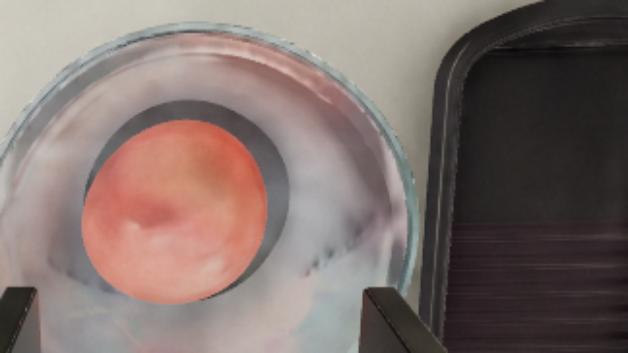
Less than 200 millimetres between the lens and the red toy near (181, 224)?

Yep.

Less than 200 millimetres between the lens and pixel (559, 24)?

Nope.

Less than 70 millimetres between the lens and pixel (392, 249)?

Nope.

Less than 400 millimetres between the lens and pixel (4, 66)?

Yep.

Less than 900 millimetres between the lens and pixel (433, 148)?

Yep.

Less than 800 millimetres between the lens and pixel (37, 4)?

Yep.

